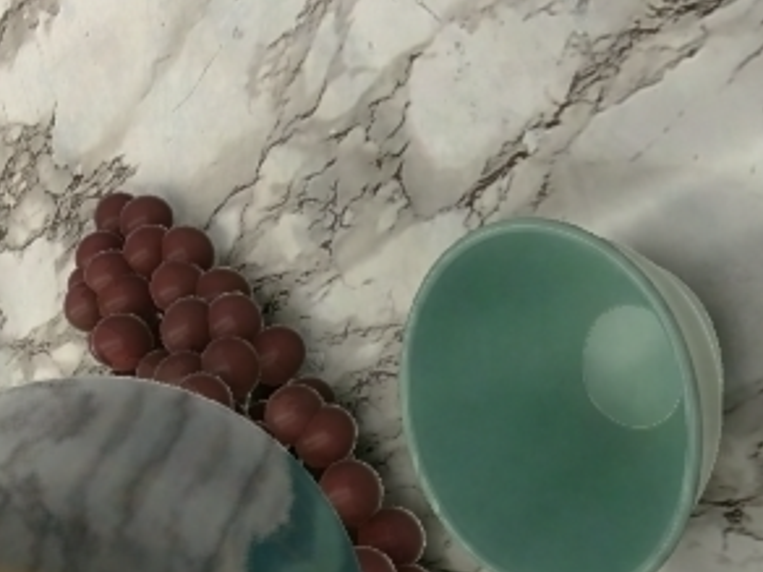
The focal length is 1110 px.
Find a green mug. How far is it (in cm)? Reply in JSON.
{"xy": [623, 387], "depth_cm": 32.4}
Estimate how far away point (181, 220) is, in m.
0.444
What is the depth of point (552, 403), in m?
0.329
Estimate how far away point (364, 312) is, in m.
0.390
